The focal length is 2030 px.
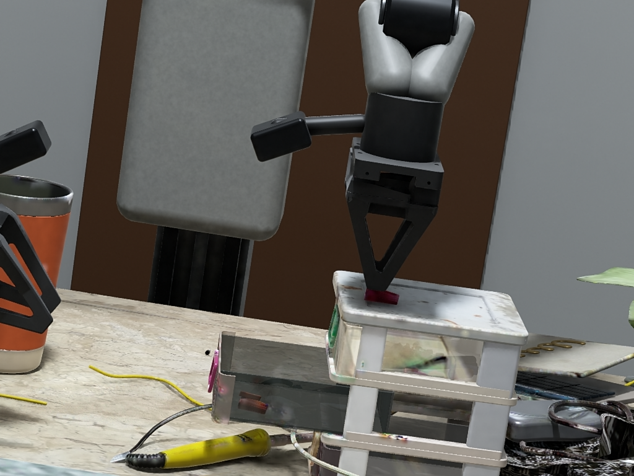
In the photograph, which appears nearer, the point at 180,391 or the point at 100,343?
the point at 180,391

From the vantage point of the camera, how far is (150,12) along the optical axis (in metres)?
2.024

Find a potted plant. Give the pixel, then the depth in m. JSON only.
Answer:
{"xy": [613, 273], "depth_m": 1.573}

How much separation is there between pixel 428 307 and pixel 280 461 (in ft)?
0.600

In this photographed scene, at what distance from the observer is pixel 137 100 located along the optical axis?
80.48 inches

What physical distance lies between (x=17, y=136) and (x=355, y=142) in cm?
25.2

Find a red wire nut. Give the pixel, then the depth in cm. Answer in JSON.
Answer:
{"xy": [383, 295], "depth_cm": 152.8}

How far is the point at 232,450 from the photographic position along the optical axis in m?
1.585

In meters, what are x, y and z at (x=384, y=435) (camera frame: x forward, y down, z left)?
(1.516, 0.147, -0.051)

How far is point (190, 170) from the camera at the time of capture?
6.733 ft

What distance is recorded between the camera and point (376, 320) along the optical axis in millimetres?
1494

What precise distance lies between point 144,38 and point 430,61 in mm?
606

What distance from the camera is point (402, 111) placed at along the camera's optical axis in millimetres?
1474

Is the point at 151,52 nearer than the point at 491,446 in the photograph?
No

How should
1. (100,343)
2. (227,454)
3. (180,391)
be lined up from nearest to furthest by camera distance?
(227,454), (180,391), (100,343)

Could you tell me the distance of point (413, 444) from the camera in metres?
1.516

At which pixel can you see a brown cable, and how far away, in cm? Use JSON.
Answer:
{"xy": [549, 453], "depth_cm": 161.9}

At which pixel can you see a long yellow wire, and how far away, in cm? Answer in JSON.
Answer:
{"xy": [104, 374], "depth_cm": 174.5}

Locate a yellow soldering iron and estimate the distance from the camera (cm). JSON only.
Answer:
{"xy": [205, 454], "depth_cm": 156.7}

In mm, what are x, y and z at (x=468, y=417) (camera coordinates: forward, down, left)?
(1626, 144, -121)

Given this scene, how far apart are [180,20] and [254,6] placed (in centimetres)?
7.5

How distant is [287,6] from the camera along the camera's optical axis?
6.605ft
